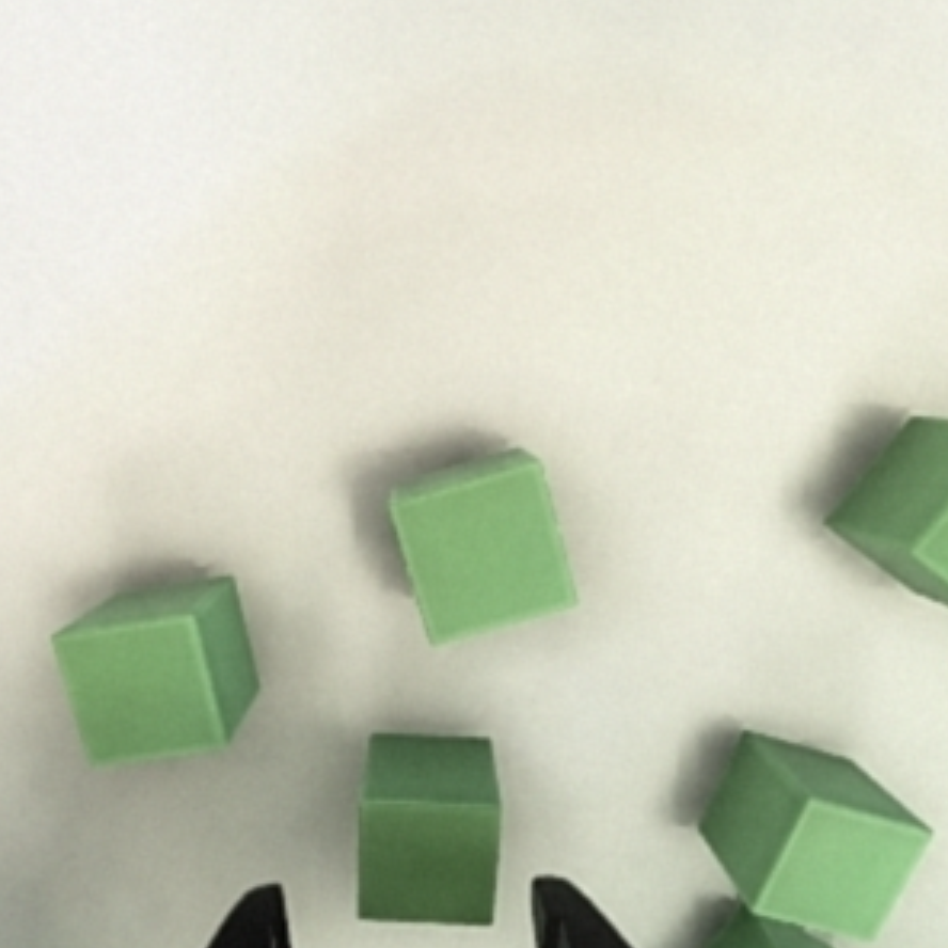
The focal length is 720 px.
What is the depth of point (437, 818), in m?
0.101
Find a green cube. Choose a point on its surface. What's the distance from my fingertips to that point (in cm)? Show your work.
Where the fingertips would meet: pixel (441, 885), depth ≈ 9.9 cm
Green cube: pixel (414, 834), depth ≈ 10.2 cm
Forward = object depth − fingertip depth = 10.2 − 9.9 = 0.3 cm
Right of the fingertips ≈ -0.4 cm
Down from the fingertips ≈ -0.6 cm
Straight-line distance = √(forward² + right² + down²) = √(0.3² + (-0.4)² + (-0.6)²) = 0.8 cm
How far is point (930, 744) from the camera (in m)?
0.122
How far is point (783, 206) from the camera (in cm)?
10.2
